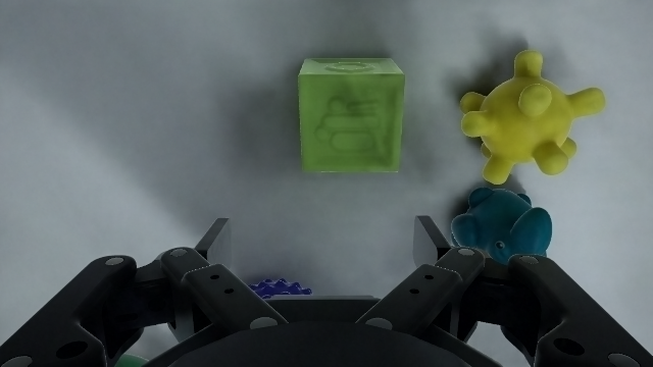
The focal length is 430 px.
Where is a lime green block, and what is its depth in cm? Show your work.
Pixel: (344, 130)
Edge pixels: (299, 115), (403, 115)
Apparent span = 403 - 299 = 104 px
Real span ≈ 5.4 cm
Depth = focal length × real span / apparent span = 430 × 5.4 / 104 = 22.3 cm
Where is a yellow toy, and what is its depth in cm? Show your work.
Pixel: (509, 132)
Edge pixels: (484, 179), (547, 80)
Apparent span = √((547 - 484)² + (179 - 80)²) = 117 px
Real span ≈ 6.4 cm
Depth = focal length × real span / apparent span = 430 × 6.4 / 117 = 23.5 cm
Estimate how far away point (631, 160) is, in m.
0.293
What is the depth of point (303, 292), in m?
0.304
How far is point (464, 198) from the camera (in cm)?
30.6
